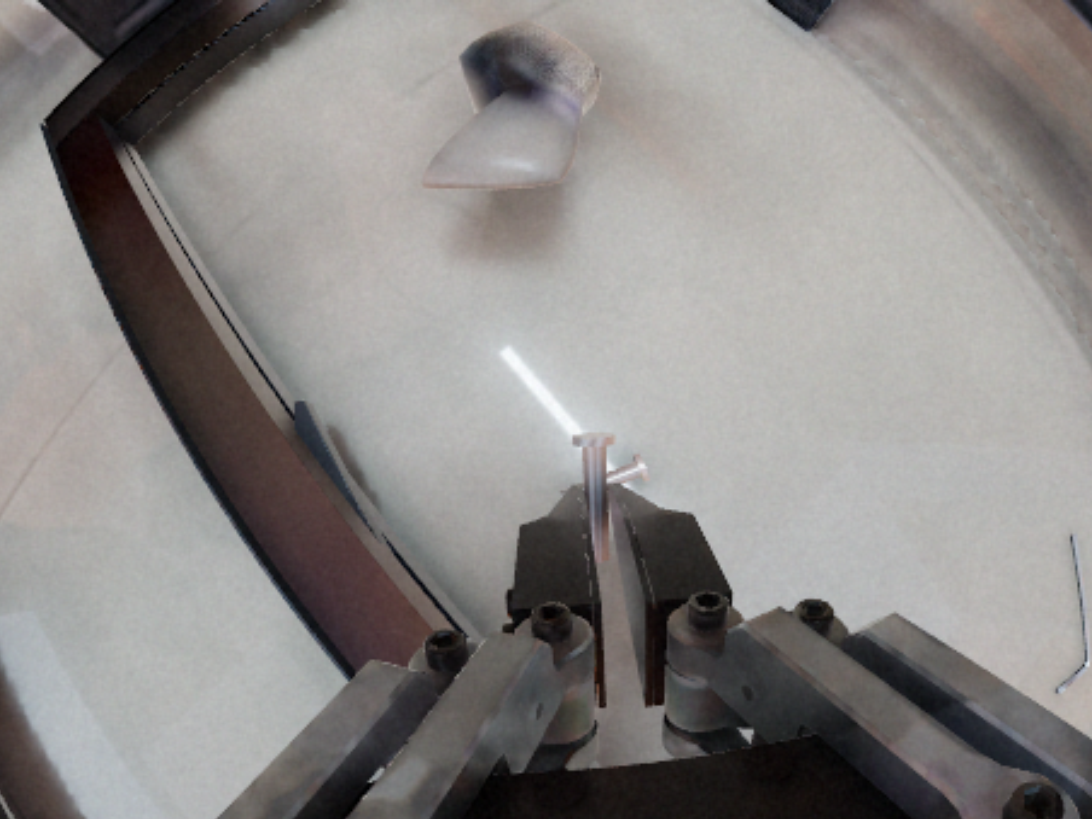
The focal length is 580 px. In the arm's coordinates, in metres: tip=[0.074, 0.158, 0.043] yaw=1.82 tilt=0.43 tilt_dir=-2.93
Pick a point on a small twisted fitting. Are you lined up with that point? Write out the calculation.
Small twisted fitting: at (539, 80)
Spot straight below the gripper: (585, 495)
Error right in the image: about -0.003 m
Error up in the image: about 0.134 m
Image right, in the arm's axes = (cos(yaw), sin(yaw)) = (cos(1.82), sin(1.82)) = (-0.247, 0.969)
Image up, in the arm's axes = (-sin(yaw), cos(yaw)) = (-0.969, -0.247)
Move = error right * image right + error up * image up = -0.003 * (-0.247, 0.969) + 0.134 * (-0.969, -0.247) = (-0.129, -0.036) m
New position = tip + move = (0.074, 0.158) + (-0.129, -0.036) = (-0.055, 0.122) m
Length of the move = sqrt((-0.129)^2 + (-0.036)^2) = 0.134 m
Lined up (within 0.02 m)? 0.134 >= 0.02, so no
